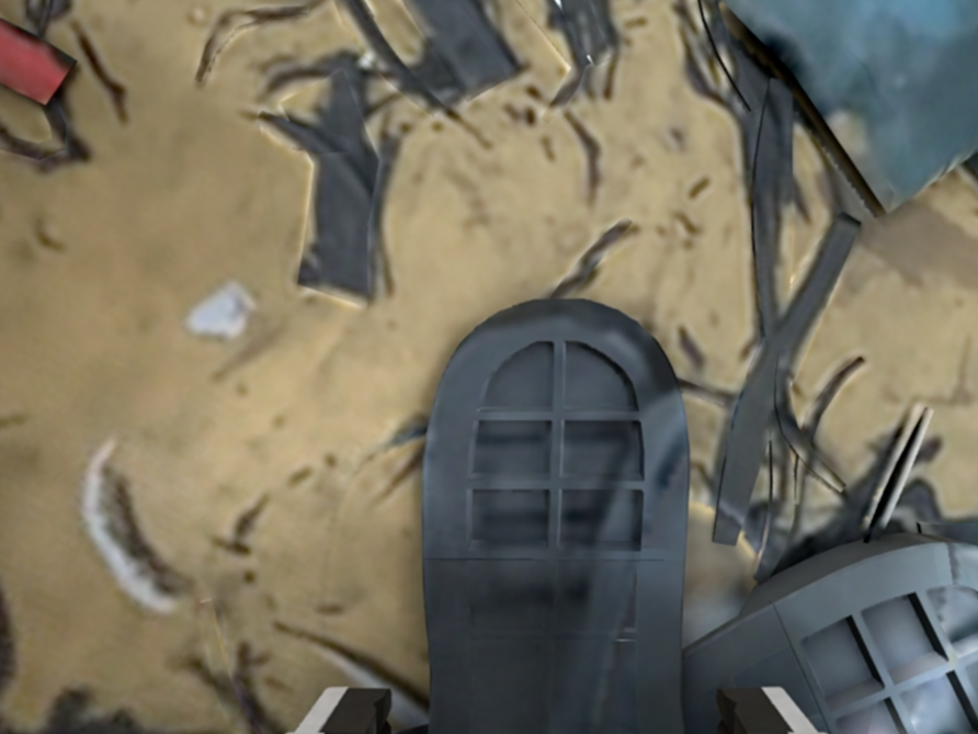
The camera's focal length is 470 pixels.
> Relative to my fingertips, how far to the side is the red strip near x=36, y=67? (in centimeters)
left: 14.7
> What move in the plane normal to the approach direction makes the tool tip face the surface at x=914, y=357 head-on? (in centimeters)
right: 11.6, then up: 8.8
> left or right to line up w/ the surface at x=126, y=121?
left
> distance from fingertips to the dark grey shoe sole near x=567, y=695? (in centimeters) Number only.
1.3
> In gripper-forward terms, how far away is the red strip near x=36, y=67 from the tips? (in centimeters) Number only.
0.8
